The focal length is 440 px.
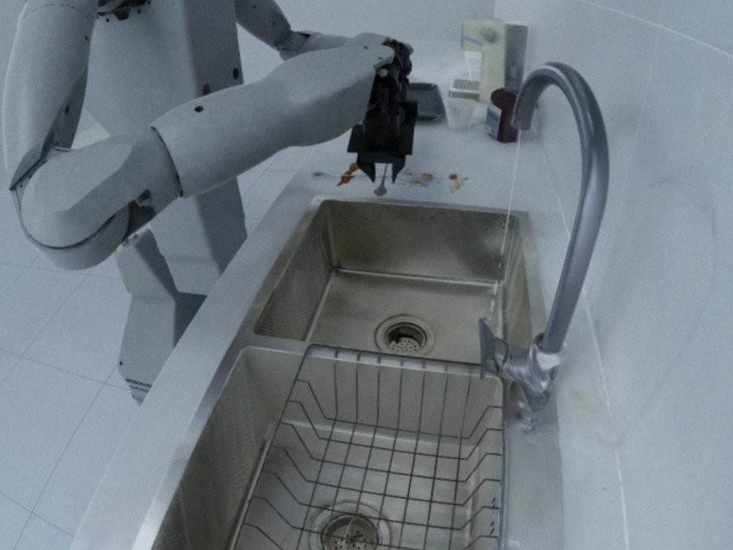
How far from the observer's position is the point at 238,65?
0.826 meters

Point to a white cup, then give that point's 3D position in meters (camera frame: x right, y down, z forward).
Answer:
[457,115], at (0.242, -0.437, 1.137)

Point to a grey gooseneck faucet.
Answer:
[542, 371]

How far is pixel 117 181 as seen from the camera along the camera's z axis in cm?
37.8

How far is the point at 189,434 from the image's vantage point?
1.537 feet

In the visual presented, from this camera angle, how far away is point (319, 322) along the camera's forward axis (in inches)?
33.21

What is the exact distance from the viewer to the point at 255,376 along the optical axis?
61.2 cm

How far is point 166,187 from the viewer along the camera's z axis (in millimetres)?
426

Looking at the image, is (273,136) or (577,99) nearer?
(577,99)

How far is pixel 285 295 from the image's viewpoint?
72.2 centimetres

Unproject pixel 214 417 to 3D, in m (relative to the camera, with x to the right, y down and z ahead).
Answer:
(-0.187, 0.172, 0.502)

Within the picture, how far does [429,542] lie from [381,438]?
182 mm

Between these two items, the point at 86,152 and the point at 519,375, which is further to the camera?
the point at 519,375

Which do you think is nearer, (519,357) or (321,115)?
(519,357)

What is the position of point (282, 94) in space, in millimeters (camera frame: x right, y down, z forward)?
(-98, -207, 477)

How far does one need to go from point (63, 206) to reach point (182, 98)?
45.2 cm

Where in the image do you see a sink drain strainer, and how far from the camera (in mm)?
(418, 339), 836 mm

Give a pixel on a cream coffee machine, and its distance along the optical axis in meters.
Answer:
(502, 44), 1.246 meters

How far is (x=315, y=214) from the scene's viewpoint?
0.837 meters

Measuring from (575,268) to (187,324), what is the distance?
1091 mm

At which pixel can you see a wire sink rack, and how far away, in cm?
[503,459], 42.3 cm

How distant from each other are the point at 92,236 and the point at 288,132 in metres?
0.248
